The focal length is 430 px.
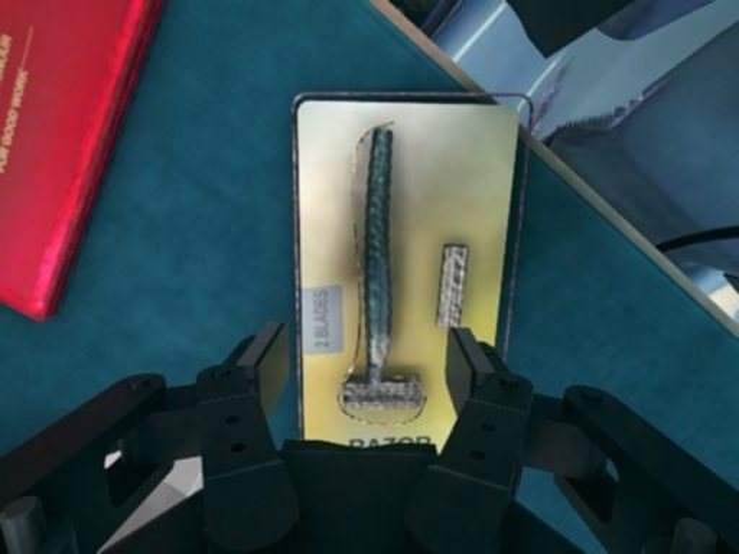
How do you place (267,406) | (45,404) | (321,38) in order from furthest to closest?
(45,404), (321,38), (267,406)

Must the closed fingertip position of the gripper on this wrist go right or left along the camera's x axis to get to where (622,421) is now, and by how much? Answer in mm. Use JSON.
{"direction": "right", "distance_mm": 56}

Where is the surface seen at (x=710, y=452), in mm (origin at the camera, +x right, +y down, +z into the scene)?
(177, 91, 221)

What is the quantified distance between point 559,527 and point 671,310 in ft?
0.432

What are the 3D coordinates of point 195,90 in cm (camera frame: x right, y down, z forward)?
(-7.4, -8.0, 18.2)

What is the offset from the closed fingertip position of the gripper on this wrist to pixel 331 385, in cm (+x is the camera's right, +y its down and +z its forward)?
(-1.8, 2.6, 5.7)

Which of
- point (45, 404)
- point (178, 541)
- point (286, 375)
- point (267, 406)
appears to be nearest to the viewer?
point (178, 541)

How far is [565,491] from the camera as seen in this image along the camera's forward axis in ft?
0.339

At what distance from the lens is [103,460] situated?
0.086 m

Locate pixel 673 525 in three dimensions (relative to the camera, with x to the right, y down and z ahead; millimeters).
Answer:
(51, 42, 72)

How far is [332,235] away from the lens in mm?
191

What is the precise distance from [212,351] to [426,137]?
144 millimetres

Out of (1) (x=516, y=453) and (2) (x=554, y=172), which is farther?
(2) (x=554, y=172)

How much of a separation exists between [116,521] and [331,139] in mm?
148

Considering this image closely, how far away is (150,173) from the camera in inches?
7.54

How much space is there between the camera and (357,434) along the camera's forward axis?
0.216 meters

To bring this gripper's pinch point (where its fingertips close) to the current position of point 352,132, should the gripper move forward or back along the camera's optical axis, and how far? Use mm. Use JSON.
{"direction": "forward", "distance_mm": 27}

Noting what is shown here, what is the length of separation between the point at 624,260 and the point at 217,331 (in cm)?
19.6

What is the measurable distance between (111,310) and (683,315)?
10.83 inches

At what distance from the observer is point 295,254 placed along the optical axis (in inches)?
7.67

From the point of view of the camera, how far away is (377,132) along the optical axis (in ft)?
0.572

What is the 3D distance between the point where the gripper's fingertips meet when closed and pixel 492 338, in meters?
0.077

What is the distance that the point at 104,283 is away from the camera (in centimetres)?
20.5

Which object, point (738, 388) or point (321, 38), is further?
point (738, 388)

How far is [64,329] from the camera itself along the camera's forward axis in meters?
0.211

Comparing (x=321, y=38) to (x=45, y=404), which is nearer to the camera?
(x=321, y=38)

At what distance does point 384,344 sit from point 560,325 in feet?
0.291
